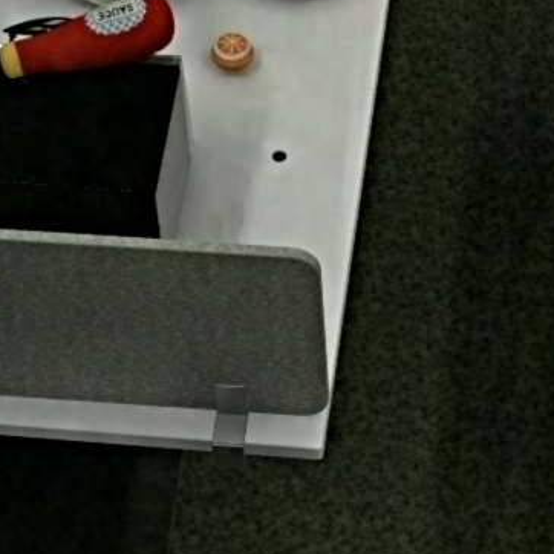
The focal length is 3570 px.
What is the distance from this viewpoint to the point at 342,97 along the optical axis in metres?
4.719

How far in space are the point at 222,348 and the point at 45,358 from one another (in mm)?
227

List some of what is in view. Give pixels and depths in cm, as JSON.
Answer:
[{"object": "toy orange", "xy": [222, 49], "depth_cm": 473.1}, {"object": "red ketchup bottle", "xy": [126, 28], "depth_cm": 445.0}]

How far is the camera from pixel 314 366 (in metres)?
4.317

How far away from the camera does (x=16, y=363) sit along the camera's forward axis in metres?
4.386

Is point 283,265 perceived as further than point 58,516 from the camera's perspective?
No

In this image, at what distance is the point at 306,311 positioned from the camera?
4.231 m

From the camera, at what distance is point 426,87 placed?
548.5 centimetres

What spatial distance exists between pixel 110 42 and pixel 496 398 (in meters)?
0.969

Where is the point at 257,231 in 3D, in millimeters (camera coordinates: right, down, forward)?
(-25, -58, 4587)

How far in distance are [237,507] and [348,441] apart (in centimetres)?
19.0

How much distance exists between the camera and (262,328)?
14.003ft

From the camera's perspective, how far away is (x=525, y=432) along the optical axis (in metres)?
5.081

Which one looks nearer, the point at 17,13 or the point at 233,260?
the point at 233,260

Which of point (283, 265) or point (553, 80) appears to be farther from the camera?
point (553, 80)

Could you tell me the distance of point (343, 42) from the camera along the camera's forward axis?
15.678ft

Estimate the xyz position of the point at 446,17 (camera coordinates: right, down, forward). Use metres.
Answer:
(0.264, -0.405, 5.572)

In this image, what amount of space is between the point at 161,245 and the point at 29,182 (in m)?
0.288
